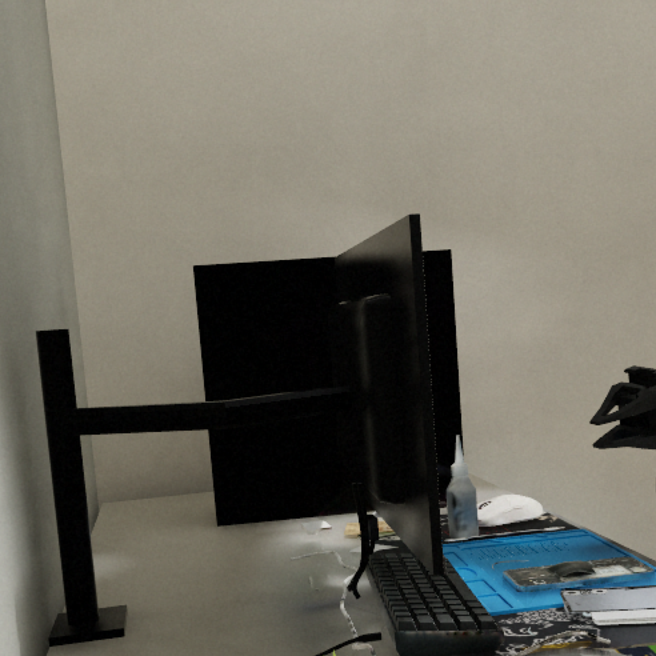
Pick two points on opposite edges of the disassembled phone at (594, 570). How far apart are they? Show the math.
Real size ≈ 16.9 cm
Opposite edges: (506, 581), (647, 565)
Apparent size = sqrt((647 - 506)^2 + (581 - 565)^2) = 142 px
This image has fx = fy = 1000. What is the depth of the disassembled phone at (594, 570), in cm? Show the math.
Distance = focal length * real size / apparent size = 1000 * 16.9 / 142 = 119.0 cm
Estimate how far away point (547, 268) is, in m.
2.110
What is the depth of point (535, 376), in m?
2.126
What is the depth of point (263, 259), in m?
1.975
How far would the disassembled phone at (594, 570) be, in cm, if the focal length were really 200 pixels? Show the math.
Distance = focal length * real size / apparent size = 200 * 16.9 / 142 = 23.8 cm
